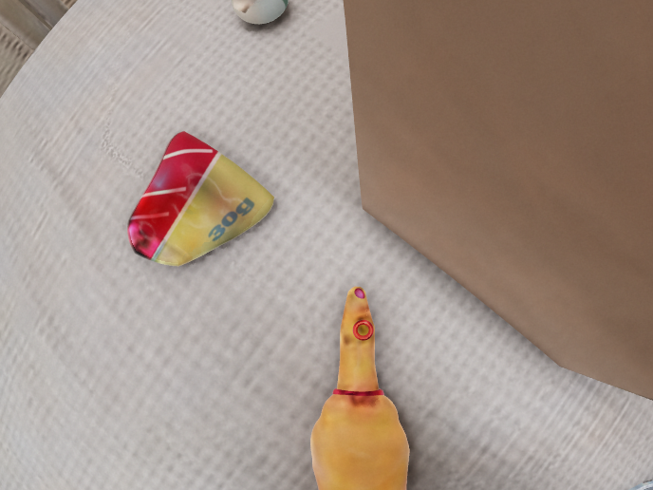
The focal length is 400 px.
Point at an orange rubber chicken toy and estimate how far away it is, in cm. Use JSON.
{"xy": [376, 456], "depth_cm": 17.2}
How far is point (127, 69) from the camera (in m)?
0.227
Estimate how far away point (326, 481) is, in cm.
18.1
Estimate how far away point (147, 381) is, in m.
0.215
